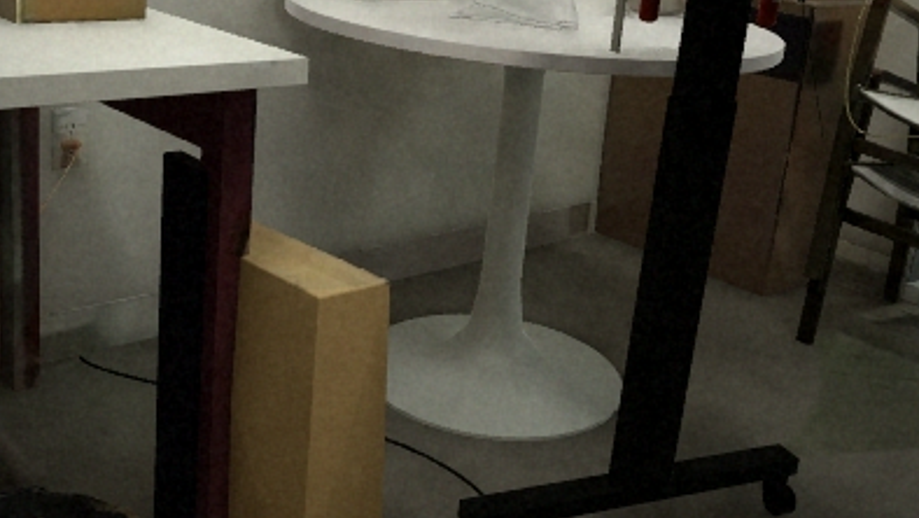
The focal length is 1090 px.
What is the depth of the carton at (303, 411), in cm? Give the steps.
Real size ~ 21.5 cm
Edges: (231, 409), (384, 414)
Size in pixels = sqrt((384 - 231)**2 + (414 - 409)**2) = 153 px
Distance = focal length * real size / size in pixels = 1090 * 21.5 / 153 = 153.2 cm
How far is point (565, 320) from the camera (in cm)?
252.4
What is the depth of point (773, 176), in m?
2.685
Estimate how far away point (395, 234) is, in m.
2.634
